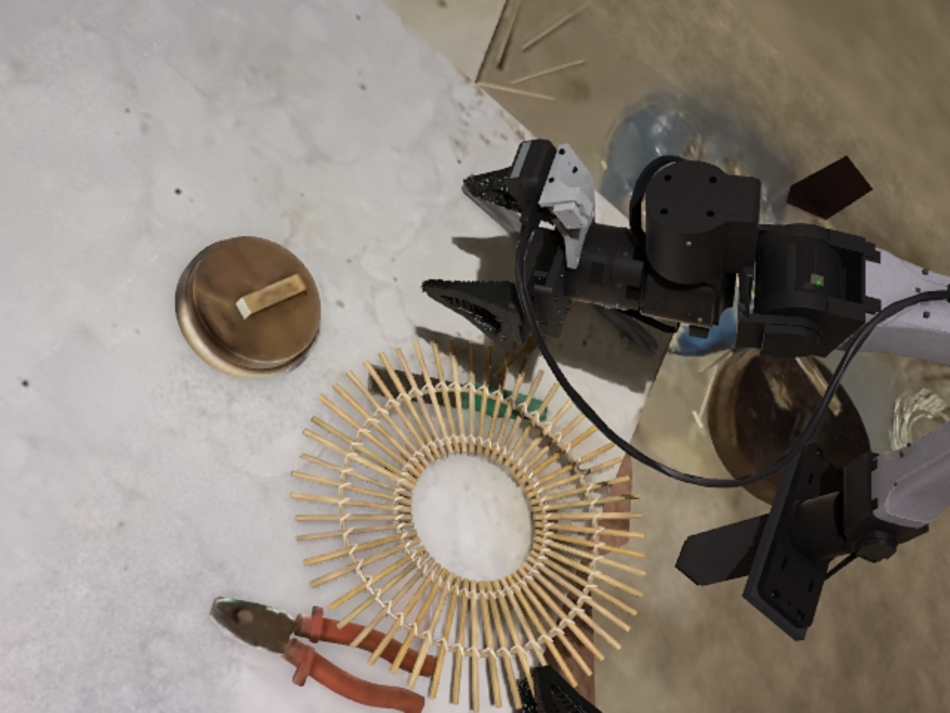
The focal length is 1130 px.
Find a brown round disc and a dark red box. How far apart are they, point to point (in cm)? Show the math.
Brown round disc: at (230, 297), depth ≈ 88.2 cm
Dark red box: at (805, 204), depth ≈ 160.6 cm
Gap in the image plane ≈ 68.3 cm
Depth gap = 160.6 − 88.2 = 72.4 cm
Straight-line distance = √(gap in the image plane² + depth gap²) = √(68.3² + 72.4²) = 99.5 cm
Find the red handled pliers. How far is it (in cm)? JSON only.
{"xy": [259, 630], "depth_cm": 83.0}
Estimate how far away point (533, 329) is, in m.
0.734
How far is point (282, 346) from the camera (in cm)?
89.3
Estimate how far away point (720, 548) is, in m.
1.250
